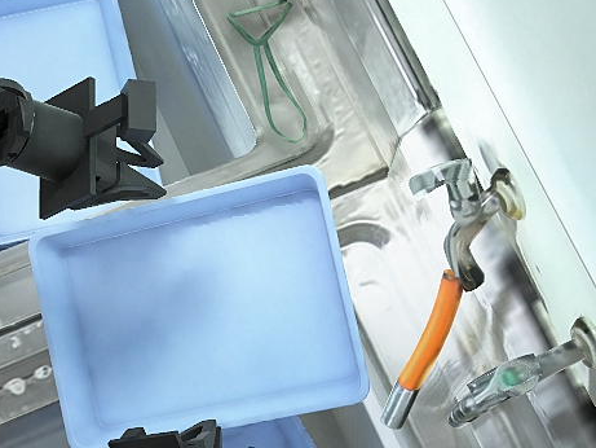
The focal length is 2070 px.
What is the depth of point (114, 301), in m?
1.829
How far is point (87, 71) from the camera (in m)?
2.266
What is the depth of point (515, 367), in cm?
163.0
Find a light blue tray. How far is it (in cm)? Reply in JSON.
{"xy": [255, 342], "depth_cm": 177.0}
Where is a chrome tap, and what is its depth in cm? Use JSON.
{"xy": [507, 198], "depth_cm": 171.8}
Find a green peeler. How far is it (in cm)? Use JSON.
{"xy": [265, 43], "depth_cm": 199.7}
